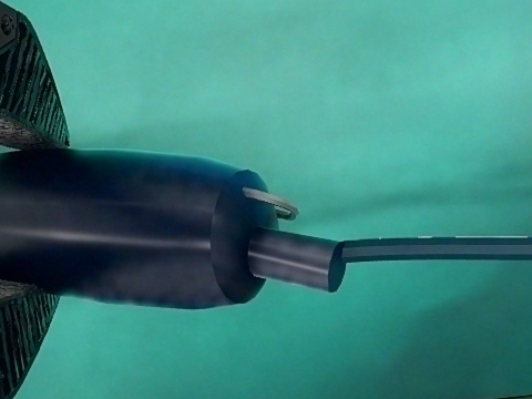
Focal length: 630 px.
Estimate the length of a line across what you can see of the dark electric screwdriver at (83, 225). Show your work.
True size ≈ 3.9 cm
Opposite edges: (79, 299), (89, 148)
Apparent size = √((89 - 79)² + (299 - 148)²) = 151 px
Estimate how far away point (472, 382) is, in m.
0.257
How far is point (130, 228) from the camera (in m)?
0.143
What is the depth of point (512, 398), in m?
0.256
